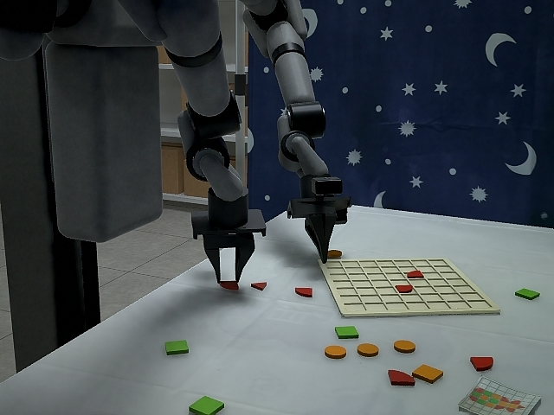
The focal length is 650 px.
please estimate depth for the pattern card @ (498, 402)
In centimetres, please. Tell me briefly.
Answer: Approximately 67.1 centimetres.
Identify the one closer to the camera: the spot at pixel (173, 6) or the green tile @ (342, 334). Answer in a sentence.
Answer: The spot at pixel (173, 6) is closer to the camera.
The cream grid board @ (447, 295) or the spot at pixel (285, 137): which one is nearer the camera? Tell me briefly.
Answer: Looks like the cream grid board @ (447, 295).
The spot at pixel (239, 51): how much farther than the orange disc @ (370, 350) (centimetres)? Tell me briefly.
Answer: Close to 75.3 centimetres.
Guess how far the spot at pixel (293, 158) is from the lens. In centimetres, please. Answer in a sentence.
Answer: I'd estimate 108.5 centimetres.
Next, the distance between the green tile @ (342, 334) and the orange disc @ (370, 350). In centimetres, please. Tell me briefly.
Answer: About 5.2 centimetres, straight-line.
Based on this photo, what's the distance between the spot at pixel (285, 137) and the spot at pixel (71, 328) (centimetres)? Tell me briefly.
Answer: Approximately 47.2 centimetres.
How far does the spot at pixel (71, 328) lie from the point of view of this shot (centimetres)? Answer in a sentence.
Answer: The spot at pixel (71, 328) sits about 106.1 centimetres away.
